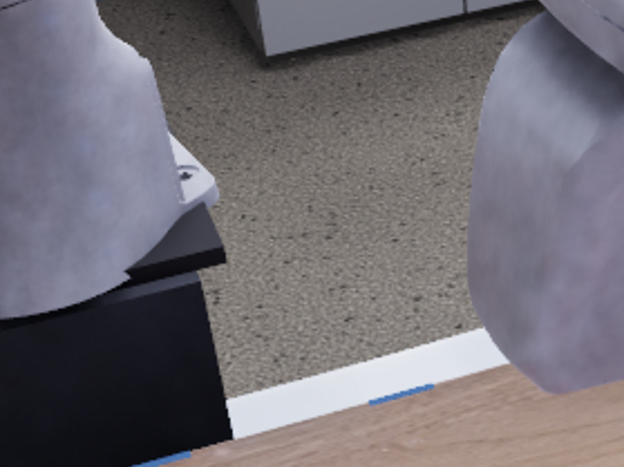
Measured from the camera, is pixel (83, 463) farther than pixel (235, 410)? Write 1 for yes and 0 for no.
Answer:
0
Depth to pixel (300, 369), please. Tell me briefly.
Answer:
Around 204.8 centimetres.
Please report the distance between the lens and pixel (115, 161). Tell me briefly.
Answer:
It's about 70.1 centimetres away.
